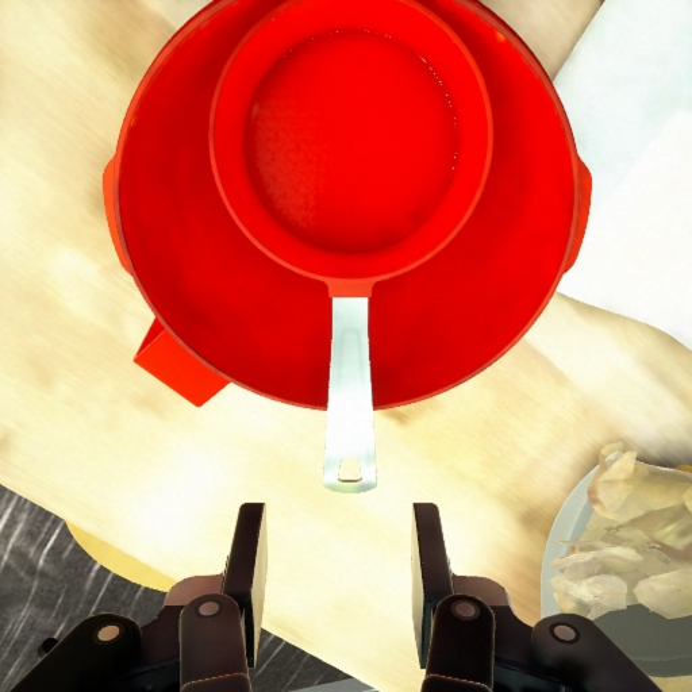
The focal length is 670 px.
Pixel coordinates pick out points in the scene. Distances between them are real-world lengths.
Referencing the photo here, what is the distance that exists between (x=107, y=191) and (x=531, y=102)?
132 millimetres

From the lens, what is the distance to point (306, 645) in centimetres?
44.7

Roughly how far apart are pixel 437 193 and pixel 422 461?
159 millimetres

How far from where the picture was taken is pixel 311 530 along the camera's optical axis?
38.7cm

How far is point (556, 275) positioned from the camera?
0.205 m

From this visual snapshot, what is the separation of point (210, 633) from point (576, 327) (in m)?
0.235

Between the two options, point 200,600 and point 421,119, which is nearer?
point 200,600

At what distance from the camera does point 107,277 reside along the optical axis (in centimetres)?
29.9

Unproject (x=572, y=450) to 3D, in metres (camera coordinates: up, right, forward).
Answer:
(-0.055, 0.119, 0.351)

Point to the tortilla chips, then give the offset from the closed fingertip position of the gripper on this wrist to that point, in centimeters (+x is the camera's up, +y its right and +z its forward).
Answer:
[604, 498], offset (-2.5, 13.1, 15.0)

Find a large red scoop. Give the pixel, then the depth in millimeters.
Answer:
(371,183), 251 millimeters

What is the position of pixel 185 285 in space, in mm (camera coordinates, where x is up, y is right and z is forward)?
(21, -57, 236)

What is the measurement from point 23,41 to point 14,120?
31 mm

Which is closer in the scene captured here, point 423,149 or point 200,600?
point 200,600

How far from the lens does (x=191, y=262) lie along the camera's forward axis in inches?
9.54

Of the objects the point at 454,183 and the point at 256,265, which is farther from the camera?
the point at 256,265

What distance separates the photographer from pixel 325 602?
1.384ft

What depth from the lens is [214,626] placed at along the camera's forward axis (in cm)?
13.0

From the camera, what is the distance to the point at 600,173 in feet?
0.878
